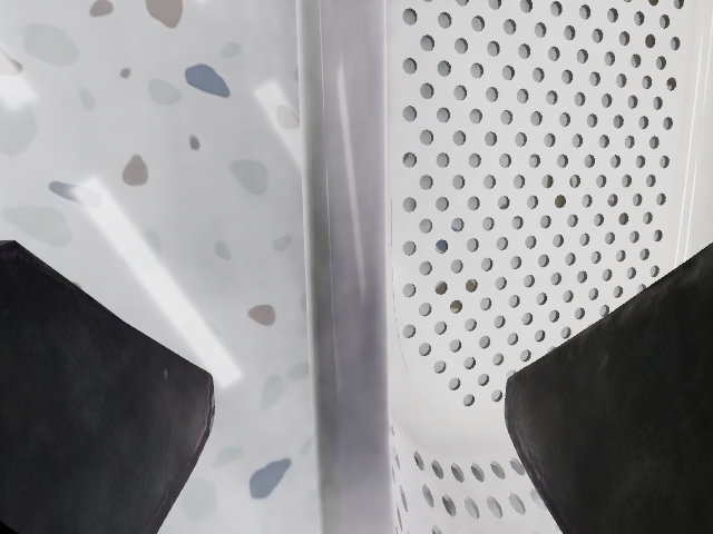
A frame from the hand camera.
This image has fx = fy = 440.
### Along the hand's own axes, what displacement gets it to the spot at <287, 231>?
left by 2.7 cm; up by 1.5 cm; forward by 7.6 cm

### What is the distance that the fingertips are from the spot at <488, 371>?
11.8 cm

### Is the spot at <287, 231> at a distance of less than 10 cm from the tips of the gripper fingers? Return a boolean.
true

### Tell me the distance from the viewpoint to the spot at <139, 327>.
15.9 cm

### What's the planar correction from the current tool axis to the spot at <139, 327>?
left by 7.8 cm; down by 1.6 cm

